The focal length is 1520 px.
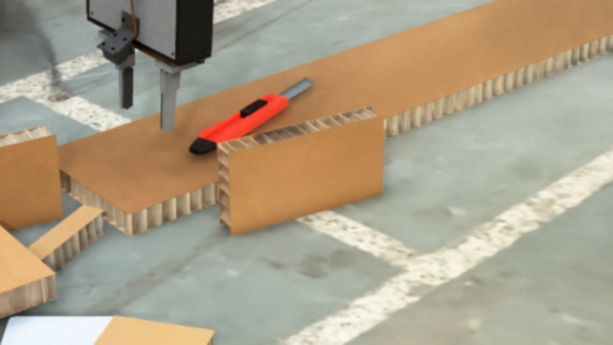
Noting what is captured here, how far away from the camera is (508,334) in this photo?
138.5 centimetres

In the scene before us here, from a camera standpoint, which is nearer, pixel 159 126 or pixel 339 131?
pixel 339 131

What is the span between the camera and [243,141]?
1.541 meters

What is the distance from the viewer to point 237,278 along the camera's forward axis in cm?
147.6

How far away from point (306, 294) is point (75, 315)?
0.219 meters

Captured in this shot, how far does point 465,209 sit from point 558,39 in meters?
0.427

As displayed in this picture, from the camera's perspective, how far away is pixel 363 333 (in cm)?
139.0

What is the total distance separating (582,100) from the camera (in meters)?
1.836

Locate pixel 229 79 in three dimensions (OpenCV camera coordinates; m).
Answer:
(-0.096, -0.116, 1.899)

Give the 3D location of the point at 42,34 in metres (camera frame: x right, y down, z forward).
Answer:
(-0.352, -0.183, 2.032)

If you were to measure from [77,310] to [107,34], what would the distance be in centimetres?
32.4

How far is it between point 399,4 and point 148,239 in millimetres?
713

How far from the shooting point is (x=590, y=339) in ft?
4.520

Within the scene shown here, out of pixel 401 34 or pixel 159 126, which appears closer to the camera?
pixel 159 126

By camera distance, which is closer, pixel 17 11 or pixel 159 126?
pixel 159 126

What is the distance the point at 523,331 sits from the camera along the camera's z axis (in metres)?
1.391

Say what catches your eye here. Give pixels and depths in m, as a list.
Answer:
- red utility knife (273, 105): 1.729 m
- brown cardboard block (253, 168): 1.528 m
- narrow brown cardboard offcut (59, 241): 1.491 m

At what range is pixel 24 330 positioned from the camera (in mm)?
1367
